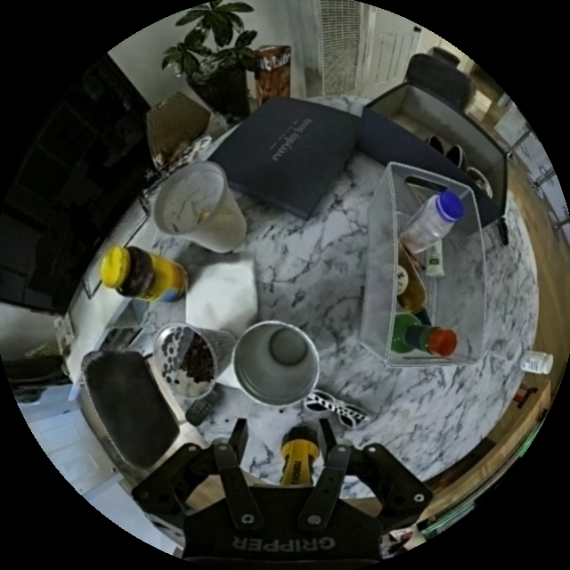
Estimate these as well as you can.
| the potted green plant @ (x=230, y=88) distance from viewpoint | 36.4 cm |
| point (x=353, y=339) distance from viewpoint | 30.8 cm |
| point (x=344, y=382) distance from viewpoint | 30.0 cm |
